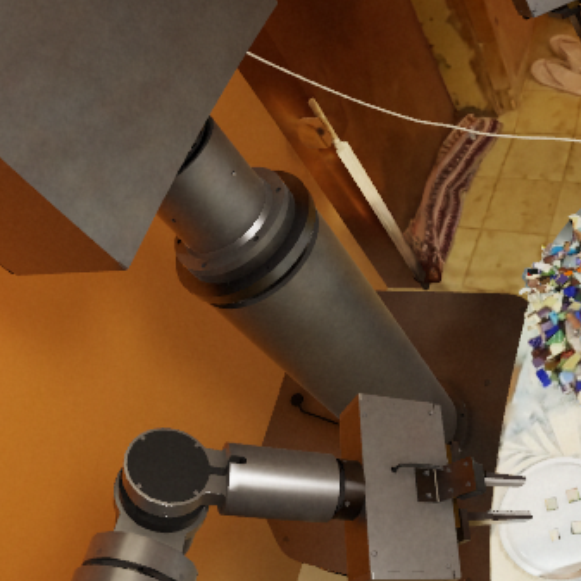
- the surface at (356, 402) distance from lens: 468 mm
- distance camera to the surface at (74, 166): 380 mm
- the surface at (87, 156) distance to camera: 388 mm
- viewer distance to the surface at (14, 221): 408 mm
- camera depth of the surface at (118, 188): 411 mm
